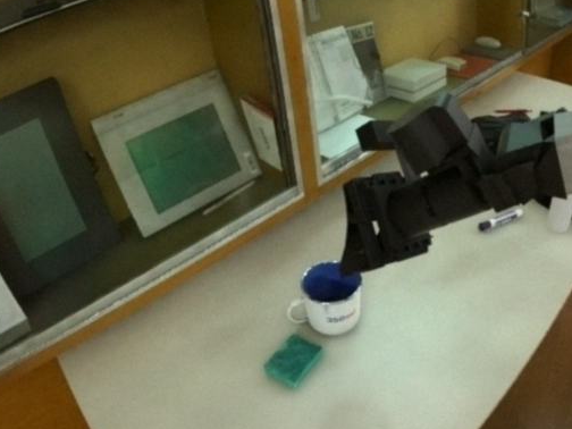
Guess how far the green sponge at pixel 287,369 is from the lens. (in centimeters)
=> 64.3 cm
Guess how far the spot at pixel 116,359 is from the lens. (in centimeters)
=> 71.0 cm
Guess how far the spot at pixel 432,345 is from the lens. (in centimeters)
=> 66.0 cm
